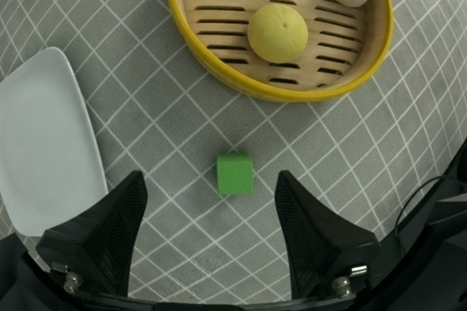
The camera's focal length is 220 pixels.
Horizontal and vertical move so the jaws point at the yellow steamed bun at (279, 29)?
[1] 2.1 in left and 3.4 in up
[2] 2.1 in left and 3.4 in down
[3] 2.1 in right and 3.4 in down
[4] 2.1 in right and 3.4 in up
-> [4]
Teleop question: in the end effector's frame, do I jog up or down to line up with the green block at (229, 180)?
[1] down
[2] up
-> [1]
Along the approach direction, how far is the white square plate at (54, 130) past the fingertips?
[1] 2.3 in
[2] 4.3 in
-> [2]
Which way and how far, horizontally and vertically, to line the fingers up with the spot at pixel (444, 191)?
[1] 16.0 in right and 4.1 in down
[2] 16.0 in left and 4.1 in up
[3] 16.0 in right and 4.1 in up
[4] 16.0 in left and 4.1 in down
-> [1]
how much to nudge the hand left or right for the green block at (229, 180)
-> 0.6 in right
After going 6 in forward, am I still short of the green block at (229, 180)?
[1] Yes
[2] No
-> [2]
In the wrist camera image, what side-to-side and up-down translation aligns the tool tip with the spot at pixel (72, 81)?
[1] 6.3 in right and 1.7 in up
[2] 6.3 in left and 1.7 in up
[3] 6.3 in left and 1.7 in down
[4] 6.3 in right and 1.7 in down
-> [2]
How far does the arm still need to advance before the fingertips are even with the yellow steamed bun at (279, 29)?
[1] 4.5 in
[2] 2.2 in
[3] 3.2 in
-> [3]
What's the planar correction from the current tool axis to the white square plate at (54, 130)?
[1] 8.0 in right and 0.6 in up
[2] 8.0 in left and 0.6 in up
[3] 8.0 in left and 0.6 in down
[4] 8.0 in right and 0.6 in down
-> [3]
